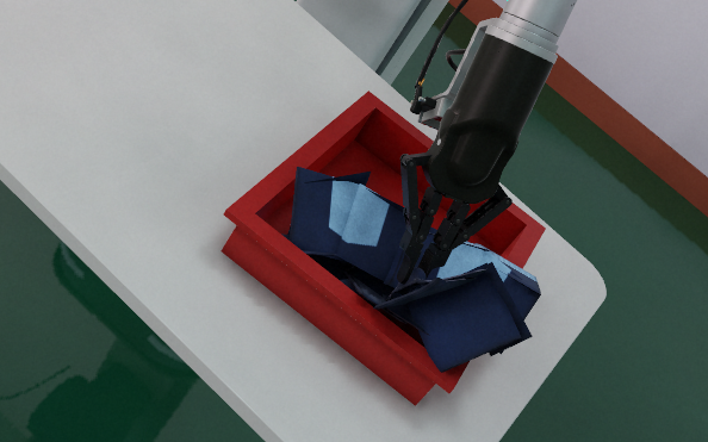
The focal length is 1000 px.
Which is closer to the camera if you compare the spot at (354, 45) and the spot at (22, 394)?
the spot at (22, 394)
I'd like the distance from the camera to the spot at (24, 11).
around 112 centimeters
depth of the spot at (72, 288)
around 184 centimeters
